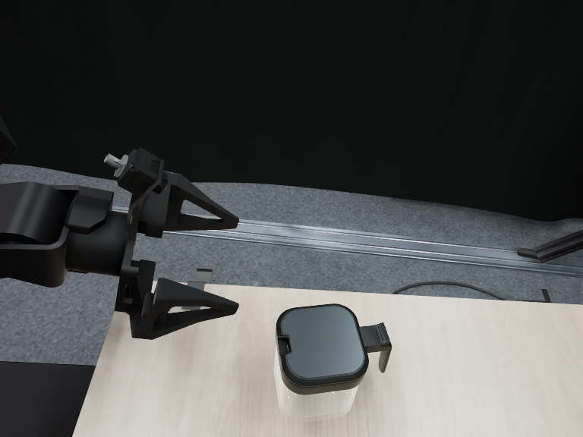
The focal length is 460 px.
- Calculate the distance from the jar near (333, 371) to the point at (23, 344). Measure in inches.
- The real-world distance between the jar near (333, 371) and the point at (23, 344) is approximately 40.8 in.
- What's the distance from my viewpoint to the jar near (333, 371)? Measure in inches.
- Relative to the camera, the jar near (333, 371) sits at a depth of 14.7 in.
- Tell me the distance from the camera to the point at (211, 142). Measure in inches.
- The camera is separated from the point at (211, 142) by 58.9 in.
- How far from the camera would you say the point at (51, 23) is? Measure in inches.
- The distance between the lens and the point at (51, 23) is 49.7 in.
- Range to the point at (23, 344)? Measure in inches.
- The point at (23, 344) appears at a camera distance of 44.4 in.
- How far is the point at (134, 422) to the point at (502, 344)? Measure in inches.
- A straight line from the point at (134, 422) to the point at (502, 344) would be 15.1 in long.
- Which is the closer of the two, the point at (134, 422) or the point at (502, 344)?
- Of the point at (134, 422) and the point at (502, 344), nearest the camera position is the point at (134, 422).
